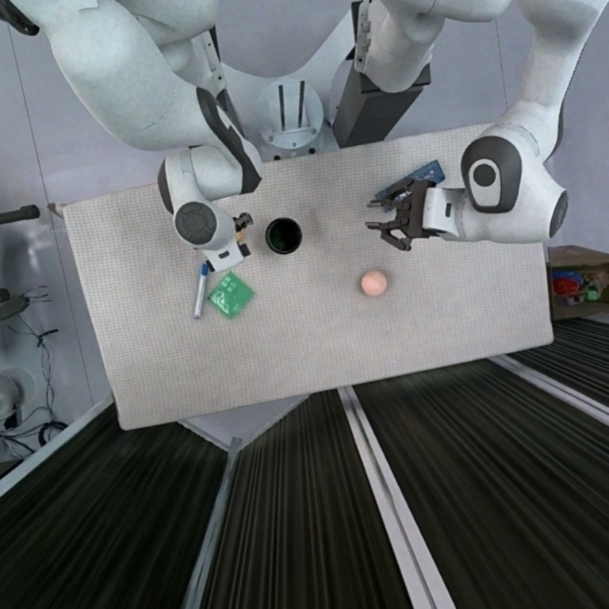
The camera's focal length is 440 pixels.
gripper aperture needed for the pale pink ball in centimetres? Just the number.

6

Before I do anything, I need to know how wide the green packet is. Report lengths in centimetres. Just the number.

9

